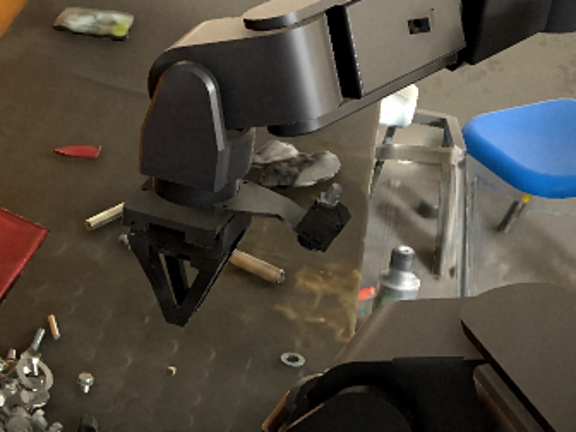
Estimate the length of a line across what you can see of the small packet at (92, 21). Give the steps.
Actual size ≈ 8.4 cm
Edges: (56, 17), (130, 27)
Size in the image = √((130 - 56)² + (27 - 17)²) = 75 px
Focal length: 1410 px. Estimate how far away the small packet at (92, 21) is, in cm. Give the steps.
Distance = focal length × actual size / size in the image = 1410 × 8.4 / 75 = 157.9 cm
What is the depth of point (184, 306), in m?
0.971
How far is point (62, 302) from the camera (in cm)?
109.8
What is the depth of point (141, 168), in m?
0.911
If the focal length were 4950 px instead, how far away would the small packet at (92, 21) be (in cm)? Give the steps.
Distance = focal length × actual size / size in the image = 4950 × 8.4 / 75 = 554.4 cm
